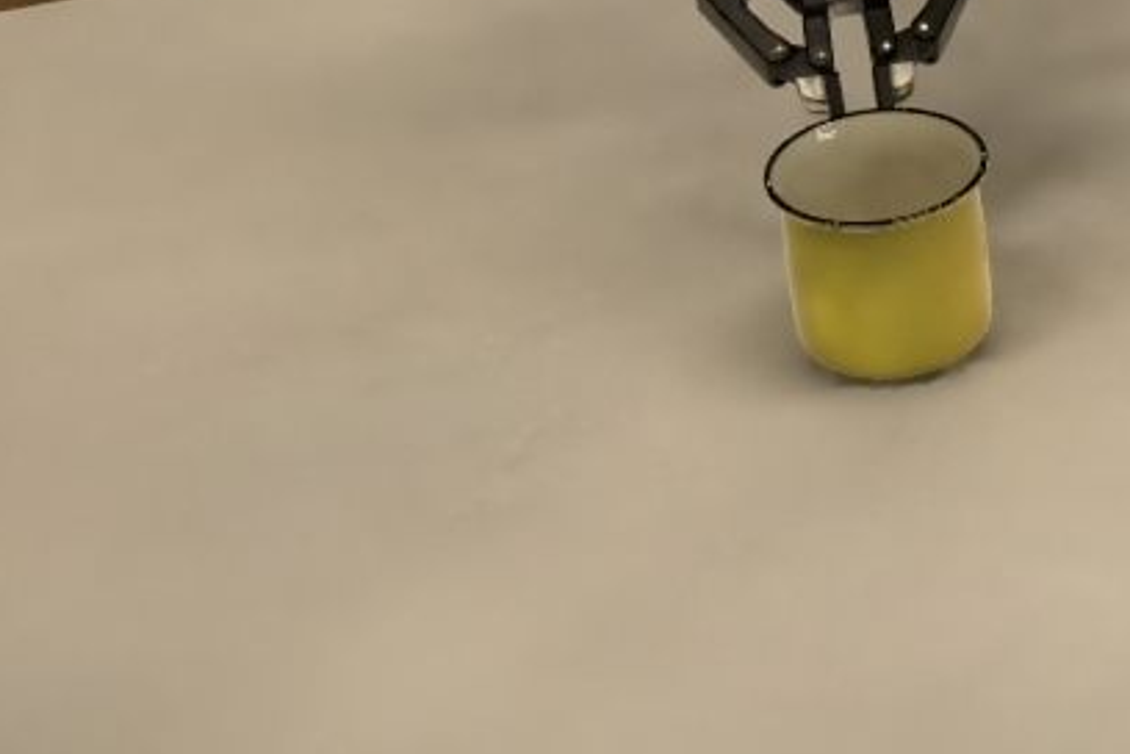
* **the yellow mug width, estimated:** 9 centimetres
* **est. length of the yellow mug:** 12 centimetres
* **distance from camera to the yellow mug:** 150 centimetres
